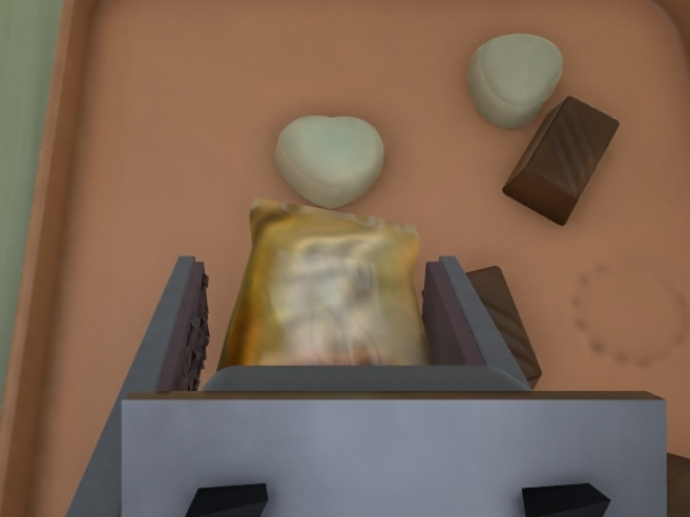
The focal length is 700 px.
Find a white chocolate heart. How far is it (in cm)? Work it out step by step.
Position in the image: (528, 71)
Opposite edges: (483, 115), (539, 36)
Span in the image = sqrt((539 - 483)**2 + (115 - 36)**2) = 97 px
True span ~ 3.2 cm
Distance from the camera = focal length * true span / span in the image = 700 * 3.2 / 97 = 23.1 cm
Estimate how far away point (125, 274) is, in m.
0.21
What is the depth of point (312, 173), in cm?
21.2
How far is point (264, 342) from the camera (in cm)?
14.3
